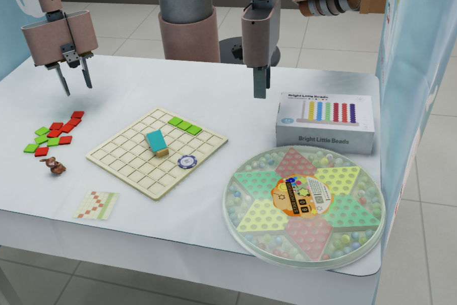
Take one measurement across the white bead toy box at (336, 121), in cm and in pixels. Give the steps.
True size ≈ 18.8 cm
Opposite edges: (276, 117), (374, 125)
Apparent size = √((374 - 276)² + (125 - 117)²) = 98 px
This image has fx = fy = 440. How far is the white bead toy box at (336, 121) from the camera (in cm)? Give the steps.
Distance from the camera = focal length · true size / apparent size = 440 · 18.8 / 98 = 84.4 cm
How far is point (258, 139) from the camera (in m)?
0.95
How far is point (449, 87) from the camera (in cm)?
232.0
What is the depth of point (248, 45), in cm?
73.5
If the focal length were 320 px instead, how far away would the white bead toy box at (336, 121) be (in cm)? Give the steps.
Distance from the camera = focal length · true size / apparent size = 320 · 18.8 / 98 = 61.4 cm
